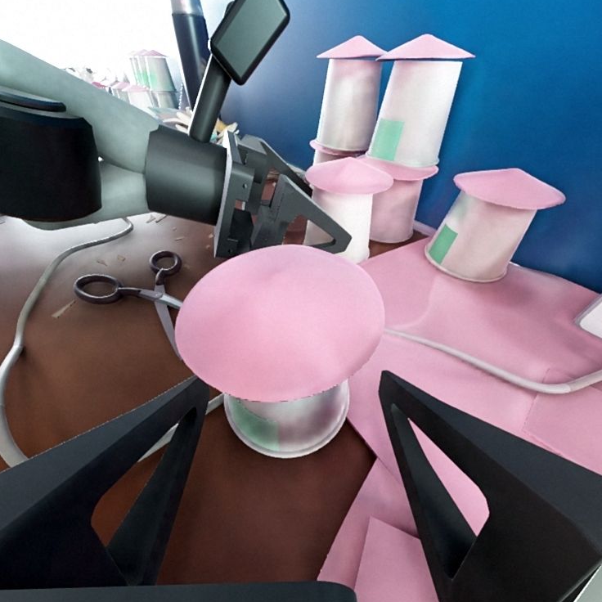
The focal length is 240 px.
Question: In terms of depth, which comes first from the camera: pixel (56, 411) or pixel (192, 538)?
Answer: Pixel (192, 538).

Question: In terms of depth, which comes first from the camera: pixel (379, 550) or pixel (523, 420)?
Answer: Pixel (379, 550).

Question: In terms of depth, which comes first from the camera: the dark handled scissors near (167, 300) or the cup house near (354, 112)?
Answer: The dark handled scissors.

